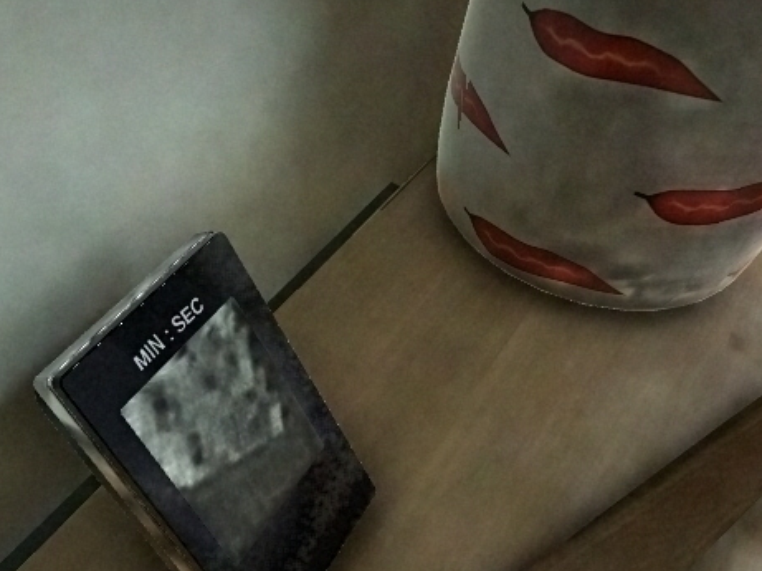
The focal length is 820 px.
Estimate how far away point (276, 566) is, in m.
0.204
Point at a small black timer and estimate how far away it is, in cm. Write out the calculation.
Location: (233, 510)
Edge pixels: (134, 524), (312, 380)
Apparent size = sqrt((312 - 134)**2 + (524 - 380)**2) = 229 px
Physical size ~ 5.7 cm
Distance from the camera = focal length * physical size / apparent size = 820 * 5.7 / 229 = 20.4 cm
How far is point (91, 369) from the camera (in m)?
0.168
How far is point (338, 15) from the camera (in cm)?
24.3
